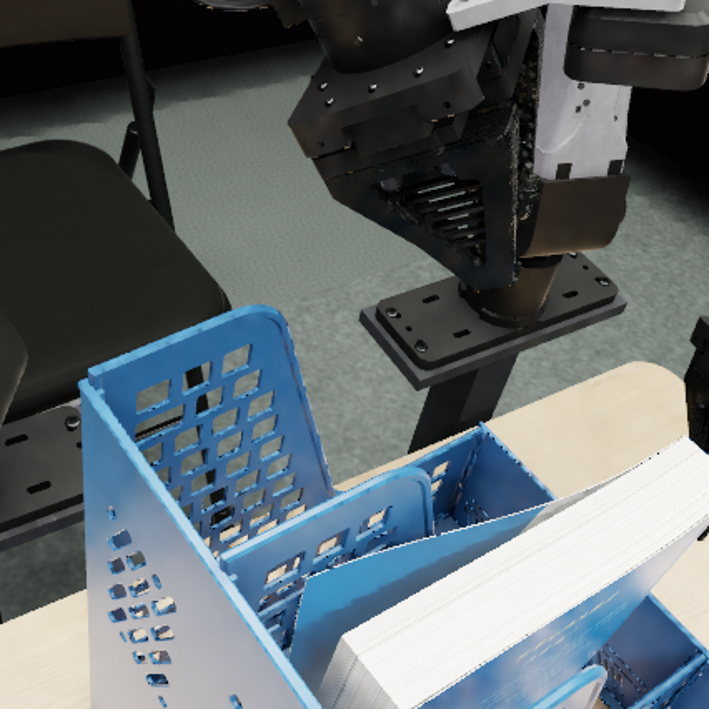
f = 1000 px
(1) Can you tell how far the blue plastic file rack at (233,646) is from the camera, in cm?
Solution: 30.0 cm
(2) Let me know the depth of the spot at (70,64). (in cm)
Solution: 168.1 cm
(3) checking depth order, the spot at (248,433) or the spot at (323,405) nearer the camera?
Solution: The spot at (248,433)
(4) How far does the camera sit from the spot at (463,523), in cm?
Solution: 64.1 cm
